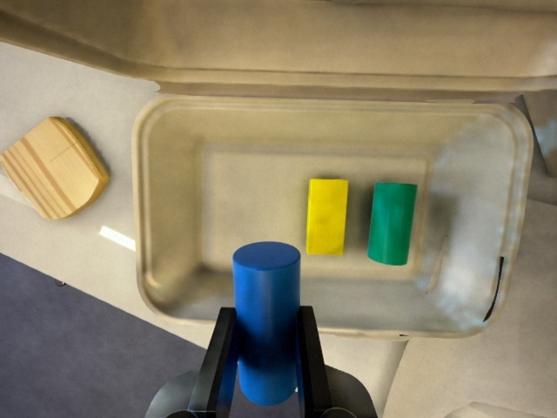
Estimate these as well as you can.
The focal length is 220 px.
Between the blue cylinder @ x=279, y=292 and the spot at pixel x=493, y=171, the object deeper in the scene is the spot at pixel x=493, y=171.
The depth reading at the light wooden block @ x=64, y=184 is 176 mm.
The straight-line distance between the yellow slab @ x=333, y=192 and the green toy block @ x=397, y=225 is 48 mm.
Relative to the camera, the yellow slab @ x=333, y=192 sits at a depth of 164 mm.
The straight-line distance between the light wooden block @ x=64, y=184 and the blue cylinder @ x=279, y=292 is 200 mm.
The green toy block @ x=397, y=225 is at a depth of 151 mm.
